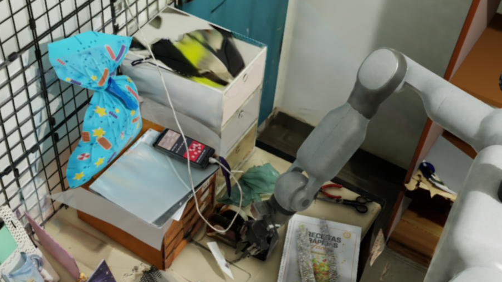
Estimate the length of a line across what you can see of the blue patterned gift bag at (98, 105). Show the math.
Actual span: about 35.2 cm
Opposite edges: (88, 30), (107, 164)
Apparent span = sqrt((107 - 88)^2 + (164 - 30)^2) = 135 px
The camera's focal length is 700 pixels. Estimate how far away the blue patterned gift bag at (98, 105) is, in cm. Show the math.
Depth = focal length * actual span / apparent span = 700 * 35.2 / 135 = 182.5 cm
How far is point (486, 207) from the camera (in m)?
1.26
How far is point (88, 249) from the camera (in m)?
1.98
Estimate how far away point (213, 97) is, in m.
1.83
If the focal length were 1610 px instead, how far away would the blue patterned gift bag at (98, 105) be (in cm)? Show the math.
Depth = focal length * actual span / apparent span = 1610 * 35.2 / 135 = 419.8 cm
